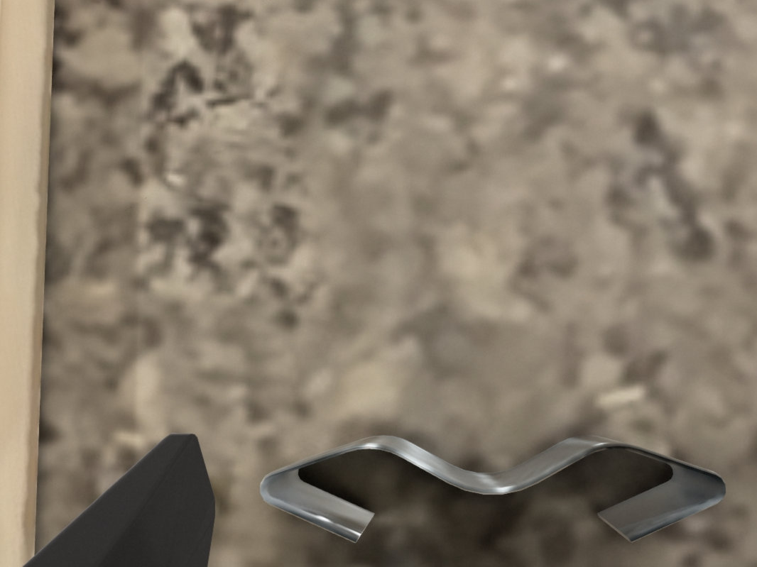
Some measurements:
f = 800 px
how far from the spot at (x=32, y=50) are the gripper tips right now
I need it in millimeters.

103 millimeters.

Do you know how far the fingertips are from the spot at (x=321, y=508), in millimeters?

33 millimeters.

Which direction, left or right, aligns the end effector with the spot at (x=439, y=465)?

Left.

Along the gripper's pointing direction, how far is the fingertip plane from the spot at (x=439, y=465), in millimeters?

12 millimeters.

